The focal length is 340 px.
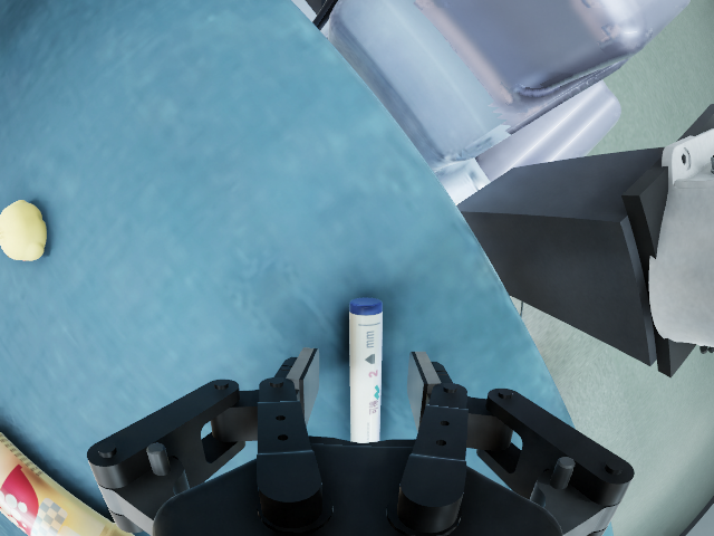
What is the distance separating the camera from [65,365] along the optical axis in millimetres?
153

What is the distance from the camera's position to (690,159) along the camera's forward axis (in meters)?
0.159

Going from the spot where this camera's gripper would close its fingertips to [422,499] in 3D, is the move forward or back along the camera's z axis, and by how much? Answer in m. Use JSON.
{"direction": "back", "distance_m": 0.100}

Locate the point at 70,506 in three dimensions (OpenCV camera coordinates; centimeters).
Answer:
(-21.2, 17.6, 14.6)

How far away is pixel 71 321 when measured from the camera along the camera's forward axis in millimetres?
150

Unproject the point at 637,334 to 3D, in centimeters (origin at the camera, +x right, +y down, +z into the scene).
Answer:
(23.1, 5.5, 21.3)

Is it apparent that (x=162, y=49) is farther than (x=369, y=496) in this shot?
Yes

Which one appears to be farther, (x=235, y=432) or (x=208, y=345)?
(x=208, y=345)

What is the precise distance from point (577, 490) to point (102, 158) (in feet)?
0.763

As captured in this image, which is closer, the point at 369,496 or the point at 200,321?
the point at 369,496

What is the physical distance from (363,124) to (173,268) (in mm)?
116

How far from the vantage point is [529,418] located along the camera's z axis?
86 mm

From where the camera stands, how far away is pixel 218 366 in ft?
0.538

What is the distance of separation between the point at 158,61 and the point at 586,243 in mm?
313

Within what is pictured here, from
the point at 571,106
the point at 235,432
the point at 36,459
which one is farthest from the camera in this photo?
the point at 571,106

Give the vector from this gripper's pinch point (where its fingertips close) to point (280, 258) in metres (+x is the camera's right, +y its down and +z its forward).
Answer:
(-0.039, -0.052, 0.009)

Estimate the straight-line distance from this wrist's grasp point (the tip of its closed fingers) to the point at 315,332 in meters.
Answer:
0.033

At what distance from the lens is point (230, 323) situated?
0.528 feet

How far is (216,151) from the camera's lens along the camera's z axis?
14.6cm

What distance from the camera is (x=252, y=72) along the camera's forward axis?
14.1 cm

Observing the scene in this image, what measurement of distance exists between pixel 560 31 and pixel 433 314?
0.228m

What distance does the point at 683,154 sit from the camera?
16.1 centimetres

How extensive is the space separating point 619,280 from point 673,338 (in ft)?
0.226

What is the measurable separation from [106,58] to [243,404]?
0.190 meters

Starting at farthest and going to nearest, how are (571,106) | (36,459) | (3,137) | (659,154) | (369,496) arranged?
(571,106) → (659,154) → (36,459) → (3,137) → (369,496)

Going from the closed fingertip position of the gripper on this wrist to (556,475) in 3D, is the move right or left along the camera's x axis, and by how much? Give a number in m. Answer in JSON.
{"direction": "right", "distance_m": 0.046}

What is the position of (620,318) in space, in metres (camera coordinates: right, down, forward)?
(0.223, 0.043, 0.228)
